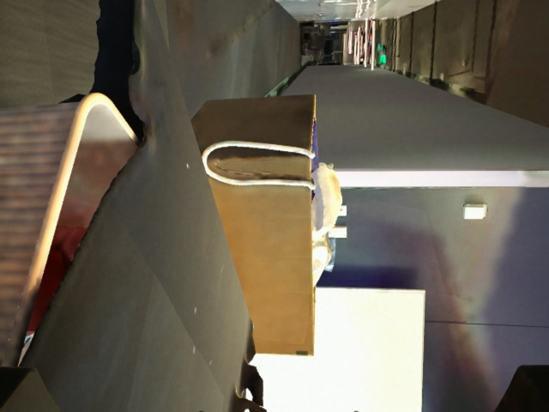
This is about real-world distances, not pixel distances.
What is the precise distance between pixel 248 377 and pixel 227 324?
14.5 centimetres

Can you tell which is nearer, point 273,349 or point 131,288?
point 131,288

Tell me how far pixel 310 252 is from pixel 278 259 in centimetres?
6.3

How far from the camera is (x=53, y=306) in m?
0.180

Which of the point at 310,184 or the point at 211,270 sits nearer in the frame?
the point at 211,270

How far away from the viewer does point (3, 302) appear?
0.190 meters

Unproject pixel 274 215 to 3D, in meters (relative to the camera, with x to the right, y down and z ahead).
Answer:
(0.001, 0.016, 0.760)

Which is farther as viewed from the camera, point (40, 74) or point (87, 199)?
point (40, 74)

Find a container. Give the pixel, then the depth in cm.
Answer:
(312, 185), 71.7 cm

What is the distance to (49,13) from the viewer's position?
1.602m

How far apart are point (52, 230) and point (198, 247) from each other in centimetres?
21.5

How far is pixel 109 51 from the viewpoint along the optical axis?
339 millimetres

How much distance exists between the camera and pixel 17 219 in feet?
0.685

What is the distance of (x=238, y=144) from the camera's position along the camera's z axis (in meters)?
0.681

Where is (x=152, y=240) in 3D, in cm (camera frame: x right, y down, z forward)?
(-8.5, 2.4, 29.9)

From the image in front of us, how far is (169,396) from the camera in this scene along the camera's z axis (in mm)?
322

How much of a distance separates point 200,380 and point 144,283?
0.173m

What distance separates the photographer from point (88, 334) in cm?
20.4
